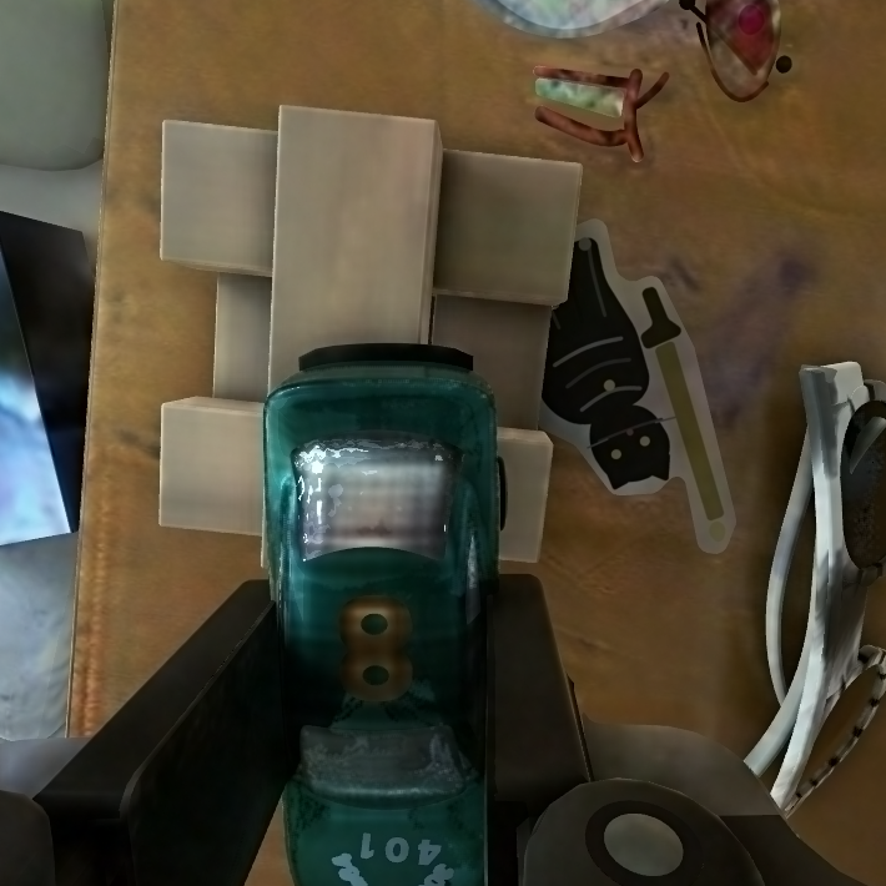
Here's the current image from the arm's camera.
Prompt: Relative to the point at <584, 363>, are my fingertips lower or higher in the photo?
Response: Lower.

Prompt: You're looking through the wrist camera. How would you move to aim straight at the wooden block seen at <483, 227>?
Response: 1.1cm right / 6.0cm up.

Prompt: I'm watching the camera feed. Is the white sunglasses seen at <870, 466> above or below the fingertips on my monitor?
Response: Above.

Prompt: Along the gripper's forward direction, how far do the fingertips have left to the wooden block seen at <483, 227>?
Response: 4.1cm.

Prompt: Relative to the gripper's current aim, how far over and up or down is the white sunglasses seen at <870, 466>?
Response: 10.0cm right / 1.2cm up.

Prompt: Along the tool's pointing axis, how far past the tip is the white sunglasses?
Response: 6.4cm.

